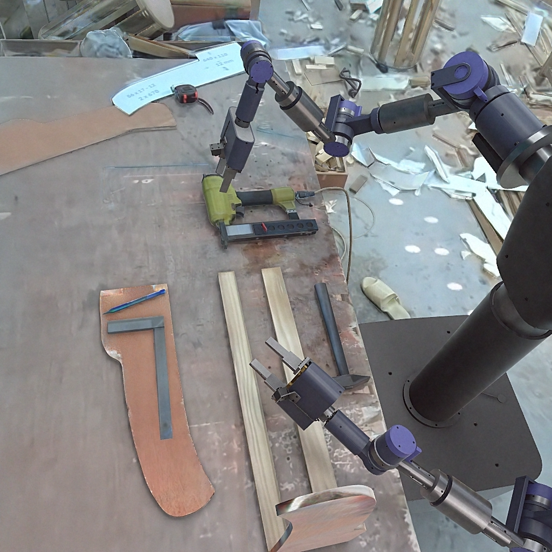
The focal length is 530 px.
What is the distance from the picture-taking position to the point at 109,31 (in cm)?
187.6

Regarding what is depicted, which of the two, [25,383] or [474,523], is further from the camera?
[25,383]

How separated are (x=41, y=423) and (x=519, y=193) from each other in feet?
8.248

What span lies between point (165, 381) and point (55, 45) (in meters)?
1.395

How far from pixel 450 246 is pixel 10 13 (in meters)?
2.414

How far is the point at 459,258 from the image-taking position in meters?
2.552

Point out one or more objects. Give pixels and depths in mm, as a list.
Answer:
- slipper (381, 297): 2303 mm
- brown template sheet (36, 142): 1607 mm
- white template strip (218, 64): 1918 mm
- grey try square (159, 342): 1280 mm
- reddish wooden panel (183, 482): 1118 mm

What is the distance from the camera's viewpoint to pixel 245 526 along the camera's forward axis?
43.24 inches

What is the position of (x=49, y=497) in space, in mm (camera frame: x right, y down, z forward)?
(-463, 453, 1085)

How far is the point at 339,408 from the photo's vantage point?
1.262 meters

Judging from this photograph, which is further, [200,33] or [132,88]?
[200,33]

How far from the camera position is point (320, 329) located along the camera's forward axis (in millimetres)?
1372

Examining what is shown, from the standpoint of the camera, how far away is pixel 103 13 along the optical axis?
1.948 metres

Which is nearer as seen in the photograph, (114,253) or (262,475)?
(262,475)

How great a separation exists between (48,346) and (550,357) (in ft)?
6.673

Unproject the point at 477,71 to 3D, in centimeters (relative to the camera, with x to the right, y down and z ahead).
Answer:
(42.5, -43.1, 112.0)

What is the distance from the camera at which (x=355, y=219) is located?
260.7cm

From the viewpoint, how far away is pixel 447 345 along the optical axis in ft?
4.670
